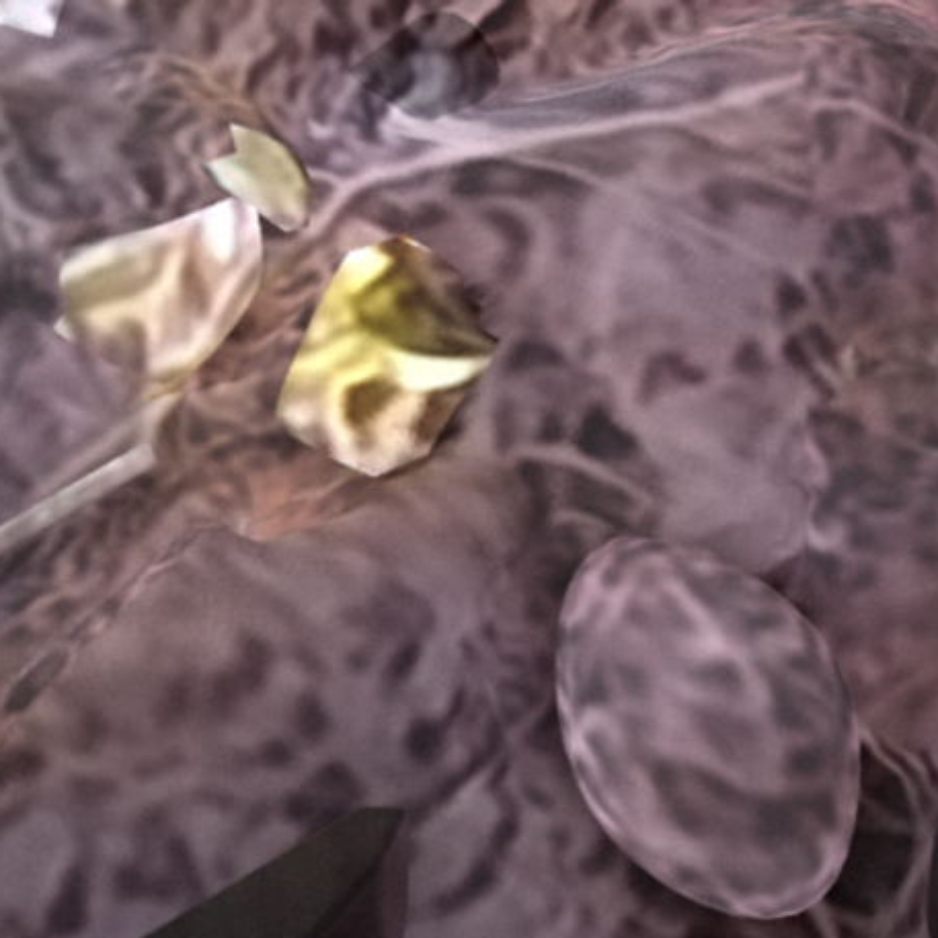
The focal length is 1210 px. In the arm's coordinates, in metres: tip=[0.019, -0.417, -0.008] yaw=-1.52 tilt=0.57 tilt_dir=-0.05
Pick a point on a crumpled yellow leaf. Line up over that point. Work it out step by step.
Crumpled yellow leaf: pixel (360, 391)
Spot straight below the gripper: (628, 888)
Gap right in the image ≈ -0.038 m
Gap up in the image ≈ 0.069 m
Image right, in the arm's axes = (cos(yaw), sin(yaw)) = (cos(-1.52), sin(-1.52)) = (0.051, -0.999)
Image up, in the arm's axes = (-sin(yaw), cos(yaw)) = (0.999, 0.051)
Move = gap right × image right + gap up × image up = -0.038 × (0.051, -0.999) + 0.069 × (0.999, 0.051) = (0.067, 0.041) m
New position = tip + move = (0.019, -0.417) + (0.067, 0.041) = (0.086, -0.376) m
Length of the move = √(0.067² + 0.041²) = 0.079 m
Lined up before moving (within 0.02 m)? 0.079 ≥ 0.02, so no
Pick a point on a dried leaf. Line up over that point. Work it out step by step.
Dried leaf: pixel (251, 165)
Spot straight below the gripper: (628, 888)
Gap right in the image ≈ -0.062 m
Gap up in the image ≈ 0.118 m
Image right, in the arm's axes = (cos(yaw), sin(yaw)) = (cos(-1.52), sin(-1.52)) = (0.051, -0.999)
Image up, in the arm's axes = (-sin(yaw), cos(yaw)) = (0.999, 0.051)
Move = gap right × image right + gap up × image up = -0.062 × (0.051, -0.999) + 0.118 × (0.999, 0.051) = (0.115, 0.068) m
New position = tip + move = (0.019, -0.417) + (0.115, 0.068) = (0.134, -0.349) m
Length of the move = √(0.115² + 0.068²) = 0.134 m
Lined up before moving (within 0.02 m)? 0.134 ≥ 0.02, so no
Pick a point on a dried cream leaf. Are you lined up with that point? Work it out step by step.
Dried cream leaf: pixel (159, 278)
Spot straight below the gripper: (628, 888)
Gap right in the image ≈ -0.075 m
Gap up in the image ≈ 0.096 m
Image right, in the arm's axes = (cos(yaw), sin(yaw)) = (cos(-1.52), sin(-1.52)) = (0.051, -0.999)
Image up, in the arm's axes = (-sin(yaw), cos(yaw)) = (0.999, 0.051)
Move = gap right × image right + gap up × image up = -0.075 × (0.051, -0.999) + 0.096 × (0.999, 0.051) = (0.092, 0.080) m
New position = tip + move = (0.019, -0.417) + (0.092, 0.080) = (0.111, -0.337) m
Length of the move = √(0.092² + 0.080²) = 0.122 m
Lined up (within 0.02 m)? 0.122 ≥ 0.02, so no
